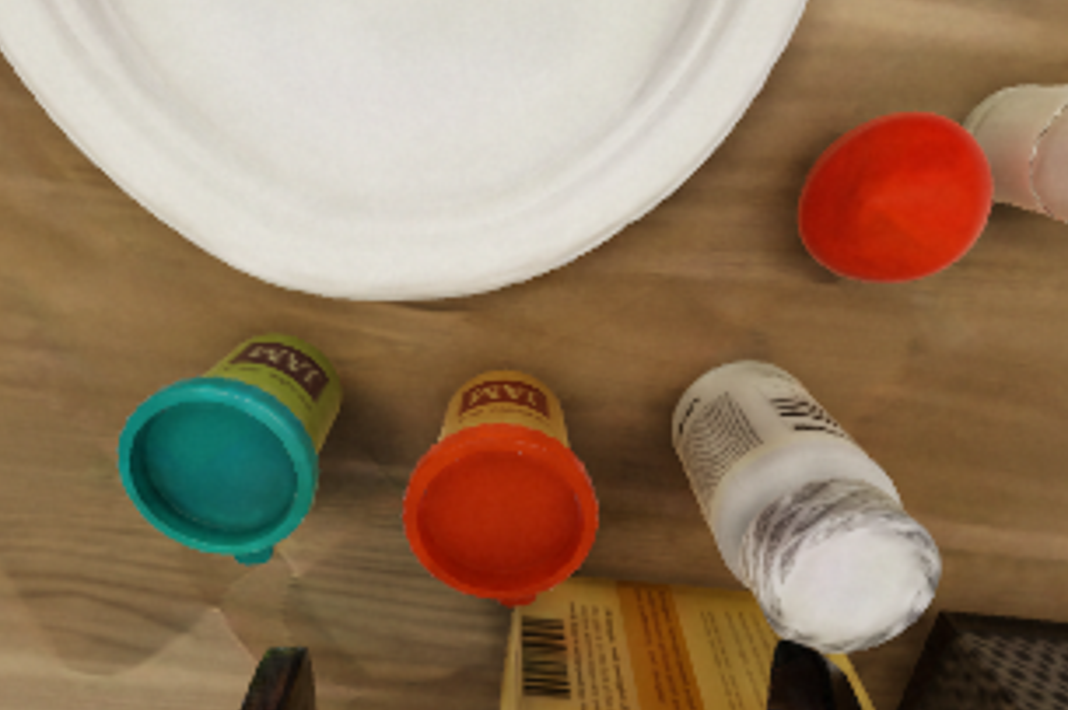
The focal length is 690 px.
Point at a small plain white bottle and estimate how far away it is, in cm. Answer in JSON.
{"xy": [1024, 110], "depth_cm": 17.5}
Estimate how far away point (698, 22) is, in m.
0.18
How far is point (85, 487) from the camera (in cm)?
24.6
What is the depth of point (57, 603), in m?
0.27
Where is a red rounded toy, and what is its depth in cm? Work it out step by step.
Position in the image: (922, 218)
Edge pixels: (896, 112), (896, 282)
Span in pixels = 282 − 112 = 170 px
Actual span ≈ 4.2 cm
Distance from the camera = focal length × actual span / span in pixels = 690 × 4.2 / 170 = 17.0 cm
